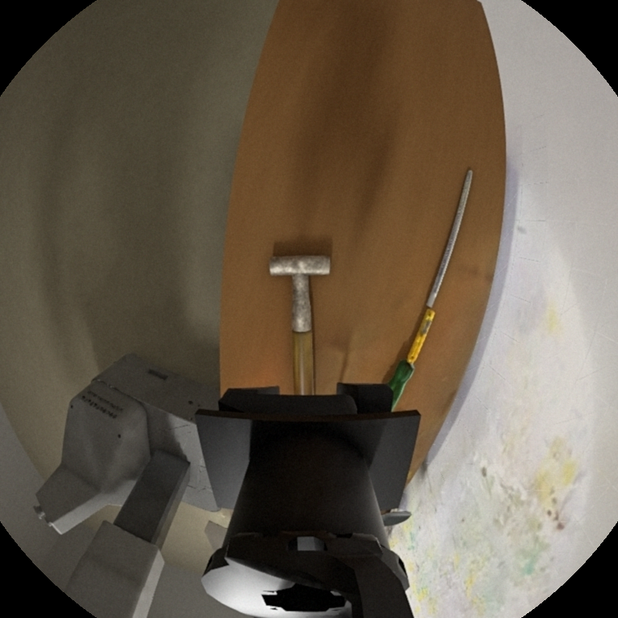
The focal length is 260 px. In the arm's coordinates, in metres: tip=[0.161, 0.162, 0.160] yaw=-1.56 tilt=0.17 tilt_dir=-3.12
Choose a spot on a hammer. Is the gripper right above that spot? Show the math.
Hammer: pixel (300, 364)
Where the gripper would land: (308, 350)
Gap right in the picture ≈ -0.009 m
Gap up in the picture ≈ -0.016 m
Picture right, in the arm's axes = (cos(yaw), sin(yaw)) = (cos(-1.56), sin(-1.56)) = (0.011, -1.000)
Picture up, in the arm's axes = (-sin(yaw), cos(yaw)) = (1.000, 0.011)
Move = gap right × picture right + gap up × picture up = -0.009 × (0.011, -1.000) + (-0.016) × (1.000, 0.011) = (-0.016, 0.009) m
Target = tip + move = (0.161, 0.162) + (-0.016, 0.009) = (0.145, 0.171) m
Distance to move = √((-0.016)² + 0.009²) = 0.018 m
Lined up (within 0.02 m)? 0.018 < 0.02, so yes
